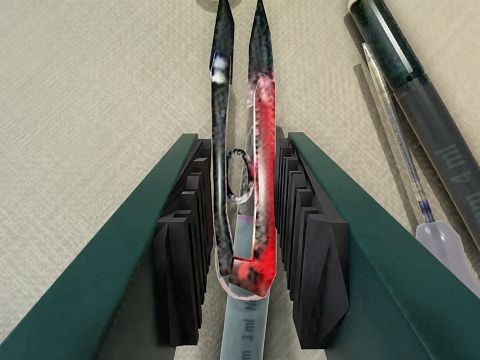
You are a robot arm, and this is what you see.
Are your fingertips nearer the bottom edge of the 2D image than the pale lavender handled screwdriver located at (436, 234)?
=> No
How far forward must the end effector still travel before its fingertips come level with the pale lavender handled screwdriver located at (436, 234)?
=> 1.8cm
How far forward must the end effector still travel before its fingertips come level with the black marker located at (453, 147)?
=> 3.5cm
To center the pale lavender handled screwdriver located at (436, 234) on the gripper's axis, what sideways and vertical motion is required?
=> Right: 7.4cm; down: 3.2cm
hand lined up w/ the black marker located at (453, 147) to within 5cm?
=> No
